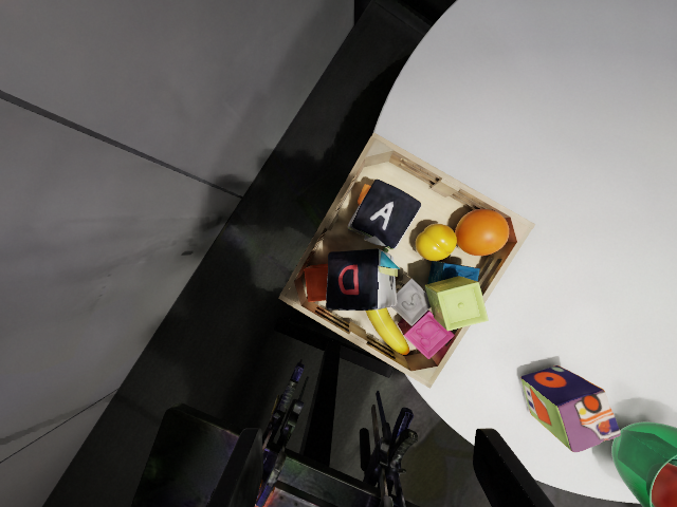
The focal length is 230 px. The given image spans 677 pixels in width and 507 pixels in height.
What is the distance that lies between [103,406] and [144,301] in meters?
0.763

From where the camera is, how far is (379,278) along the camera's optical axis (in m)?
0.286

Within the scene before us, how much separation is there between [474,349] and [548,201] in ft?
0.937

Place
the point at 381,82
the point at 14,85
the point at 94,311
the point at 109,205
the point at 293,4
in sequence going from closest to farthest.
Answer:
the point at 14,85 < the point at 109,205 < the point at 293,4 < the point at 94,311 < the point at 381,82

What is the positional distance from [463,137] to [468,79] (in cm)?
9.7

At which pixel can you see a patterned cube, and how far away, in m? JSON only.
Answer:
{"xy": [388, 224], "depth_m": 0.323}

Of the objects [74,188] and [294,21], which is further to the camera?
[294,21]

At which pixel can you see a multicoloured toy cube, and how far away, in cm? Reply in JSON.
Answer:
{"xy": [573, 420], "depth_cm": 32.6}

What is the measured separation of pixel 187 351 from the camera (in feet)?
3.993

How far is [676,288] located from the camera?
386mm

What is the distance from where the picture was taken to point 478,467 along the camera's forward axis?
0.293ft

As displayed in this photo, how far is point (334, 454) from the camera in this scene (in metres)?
1.197

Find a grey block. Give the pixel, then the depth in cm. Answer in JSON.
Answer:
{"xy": [410, 295], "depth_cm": 35.5}

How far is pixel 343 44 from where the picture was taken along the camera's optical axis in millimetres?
1107

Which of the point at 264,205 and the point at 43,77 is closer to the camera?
the point at 43,77

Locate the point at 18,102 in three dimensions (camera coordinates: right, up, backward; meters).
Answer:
(-0.529, 0.249, -0.378)

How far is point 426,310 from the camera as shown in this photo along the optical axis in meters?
0.352

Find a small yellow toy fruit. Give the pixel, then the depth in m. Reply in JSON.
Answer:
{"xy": [431, 243], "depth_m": 0.347}

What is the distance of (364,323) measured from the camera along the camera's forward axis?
1.347 ft

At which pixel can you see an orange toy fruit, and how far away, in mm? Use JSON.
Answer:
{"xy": [473, 239], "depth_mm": 339}

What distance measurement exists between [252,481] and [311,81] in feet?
4.344

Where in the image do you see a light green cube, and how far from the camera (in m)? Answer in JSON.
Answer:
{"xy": [457, 312], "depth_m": 0.301}

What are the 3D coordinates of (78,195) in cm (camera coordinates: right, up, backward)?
(-60.3, 13.4, -53.1)
